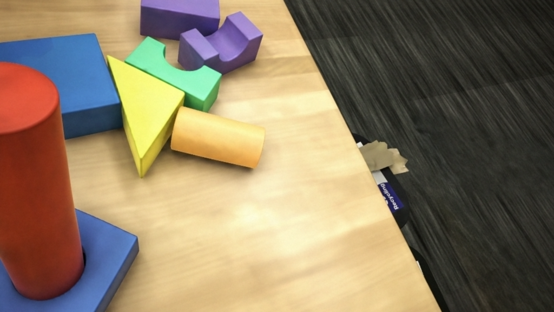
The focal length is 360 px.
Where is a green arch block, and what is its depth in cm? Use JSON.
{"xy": [147, 61], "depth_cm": 31.0}
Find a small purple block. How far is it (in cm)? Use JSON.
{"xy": [228, 44], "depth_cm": 37.0}
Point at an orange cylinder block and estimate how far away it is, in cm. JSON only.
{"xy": [205, 127], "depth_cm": 29.7}
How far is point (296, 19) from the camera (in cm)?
199.1
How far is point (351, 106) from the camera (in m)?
1.795
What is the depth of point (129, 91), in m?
0.292
